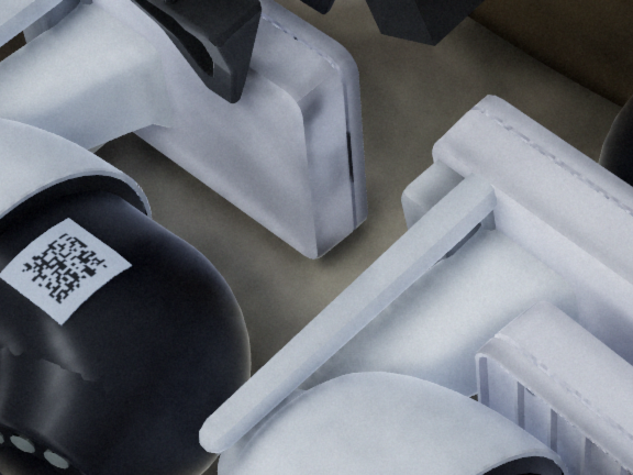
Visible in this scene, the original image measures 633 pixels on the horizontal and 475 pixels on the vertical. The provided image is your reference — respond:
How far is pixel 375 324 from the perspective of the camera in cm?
58.9

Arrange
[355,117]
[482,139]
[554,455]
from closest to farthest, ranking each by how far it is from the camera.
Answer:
[554,455]
[482,139]
[355,117]

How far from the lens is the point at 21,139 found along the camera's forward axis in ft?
1.995

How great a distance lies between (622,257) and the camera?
0.550m

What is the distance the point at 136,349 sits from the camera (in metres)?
0.560

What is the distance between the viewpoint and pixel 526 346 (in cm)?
54.2

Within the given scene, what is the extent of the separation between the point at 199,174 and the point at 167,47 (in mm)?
72

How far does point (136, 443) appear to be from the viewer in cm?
56.4

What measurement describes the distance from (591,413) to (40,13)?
10.25 inches

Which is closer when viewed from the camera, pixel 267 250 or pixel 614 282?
pixel 614 282

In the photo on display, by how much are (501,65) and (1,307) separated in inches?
10.76

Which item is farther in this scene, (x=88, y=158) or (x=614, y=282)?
(x=88, y=158)

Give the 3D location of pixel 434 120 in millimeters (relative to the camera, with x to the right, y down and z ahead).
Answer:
(49, -49, 733)

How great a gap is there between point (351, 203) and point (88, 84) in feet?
0.359

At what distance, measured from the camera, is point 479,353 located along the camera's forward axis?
54.8cm

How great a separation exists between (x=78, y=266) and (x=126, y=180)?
0.063m

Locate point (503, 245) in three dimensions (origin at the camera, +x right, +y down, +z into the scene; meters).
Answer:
(0.063, 0.003, 0.593)

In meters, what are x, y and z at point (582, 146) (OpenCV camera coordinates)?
(0.109, -0.037, 0.719)

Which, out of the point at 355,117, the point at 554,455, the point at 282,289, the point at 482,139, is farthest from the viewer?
the point at 282,289

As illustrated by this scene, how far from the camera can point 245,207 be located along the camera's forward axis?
0.698m

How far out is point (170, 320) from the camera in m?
0.567

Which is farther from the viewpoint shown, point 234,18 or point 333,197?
point 333,197

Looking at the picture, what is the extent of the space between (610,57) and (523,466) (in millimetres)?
242
